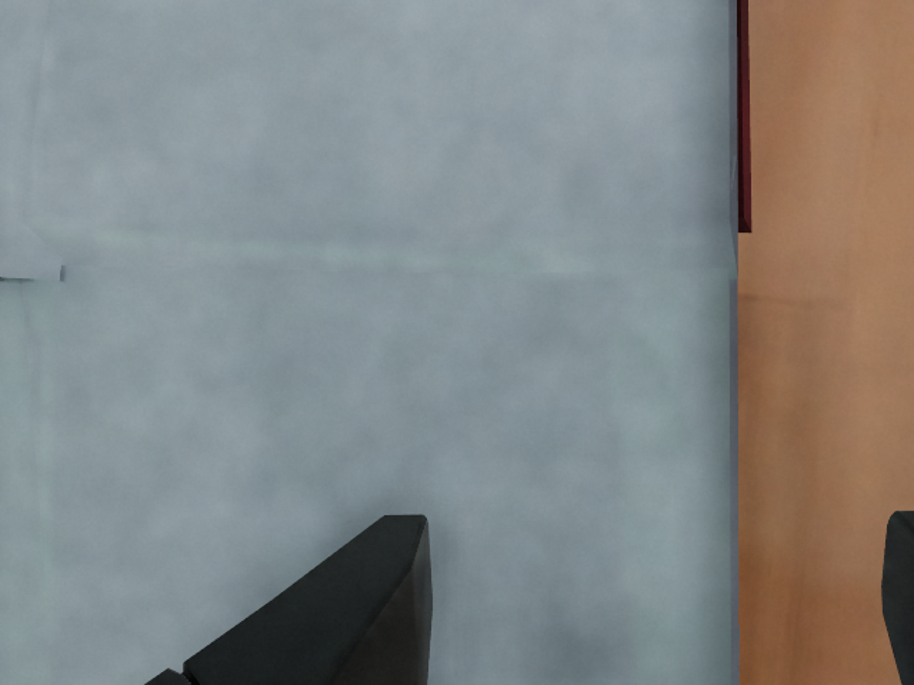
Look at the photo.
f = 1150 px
Operator: Compute the lateral displacement of the surface at (214, 189) from the center of the fingertips.
Robot: Left 1.8 inches.
Operator: How much should the hand move in the plane at right angles to the fingers to point right at the surface at (709, 427)?
Robot: Right 0.3 inches, up 0.2 inches.
Operator: My fingers vs the surface at (770, 497): how far apart, left to right?
Robot: Right 1.3 inches.
Operator: Along the line the hand is pointing, how far ahead of the fingertips does the surface at (770, 497) lie?
Robot: 4.0 inches.
